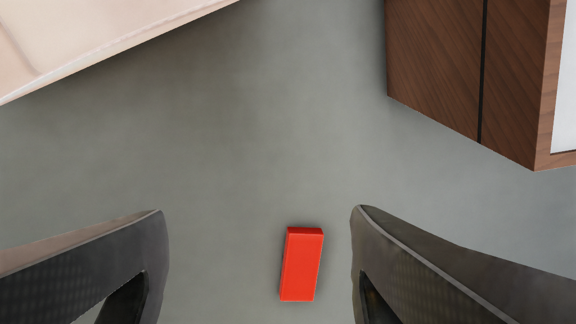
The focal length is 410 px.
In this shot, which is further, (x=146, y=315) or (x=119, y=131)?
(x=119, y=131)

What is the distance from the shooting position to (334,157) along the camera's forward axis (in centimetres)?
21.3

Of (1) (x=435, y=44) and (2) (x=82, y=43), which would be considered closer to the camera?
(1) (x=435, y=44)

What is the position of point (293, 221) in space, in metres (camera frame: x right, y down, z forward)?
(0.003, 0.032, 0.222)

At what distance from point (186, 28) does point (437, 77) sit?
10.8cm

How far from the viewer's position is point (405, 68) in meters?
0.177

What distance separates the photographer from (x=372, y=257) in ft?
0.219

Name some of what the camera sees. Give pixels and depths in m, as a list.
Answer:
- small red block (302,257): 0.221 m

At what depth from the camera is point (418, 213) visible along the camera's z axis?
0.231 meters

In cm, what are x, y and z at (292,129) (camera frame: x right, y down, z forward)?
(0.2, -1.6, 20.5)

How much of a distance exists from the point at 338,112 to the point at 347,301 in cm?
11.4

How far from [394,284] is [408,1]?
0.453 feet

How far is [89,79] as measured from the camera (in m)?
0.184

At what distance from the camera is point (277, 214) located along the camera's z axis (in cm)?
21.9

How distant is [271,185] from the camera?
0.699ft

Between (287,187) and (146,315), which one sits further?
(287,187)

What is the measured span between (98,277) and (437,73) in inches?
5.11

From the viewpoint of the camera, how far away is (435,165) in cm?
22.2
